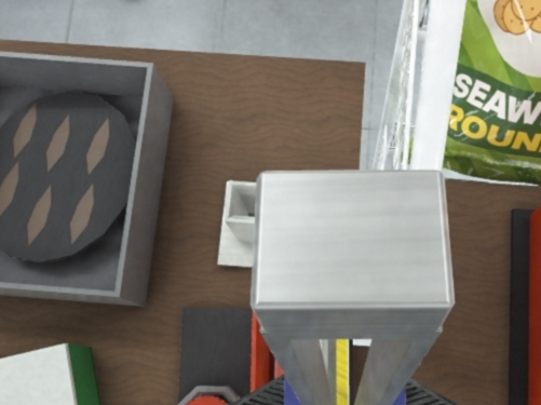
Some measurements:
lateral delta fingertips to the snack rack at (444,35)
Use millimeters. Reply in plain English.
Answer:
With respect to the gripper tips, the lateral displacement of the snack rack at (444,35) is 51 millimeters to the right.
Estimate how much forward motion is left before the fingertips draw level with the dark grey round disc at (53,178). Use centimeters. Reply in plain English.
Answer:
The forward distance from the fingertips along the gripper's axis to the dark grey round disc at (53,178) is 31.0 centimeters.
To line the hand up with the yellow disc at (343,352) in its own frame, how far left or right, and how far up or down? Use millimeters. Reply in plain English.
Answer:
The in-plane displacement from the gripper axis to the yellow disc at (343,352) amounts to 2 millimeters to the right and 38 millimeters down.
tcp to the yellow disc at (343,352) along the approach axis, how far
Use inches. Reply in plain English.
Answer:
The gripper's remaining advance to be level with the yellow disc at (343,352) is 3.0 inches.
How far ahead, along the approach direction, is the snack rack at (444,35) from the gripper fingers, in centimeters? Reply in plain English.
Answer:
Along where the gripper points, the separation between its tips and the snack rack at (444,35) is 15.7 centimeters.
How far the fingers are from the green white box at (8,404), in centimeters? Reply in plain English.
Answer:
The green white box at (8,404) sits 33.4 centimeters from the gripper's fingertips.
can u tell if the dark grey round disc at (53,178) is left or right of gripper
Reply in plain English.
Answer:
With the gripper as reference, the dark grey round disc at (53,178) sits to the left.
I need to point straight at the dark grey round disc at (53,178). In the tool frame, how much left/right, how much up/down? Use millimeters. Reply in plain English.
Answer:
The sideways and vertical offset from the gripper's axis to the dark grey round disc at (53,178) is 228 millimeters to the left and 21 millimeters down.
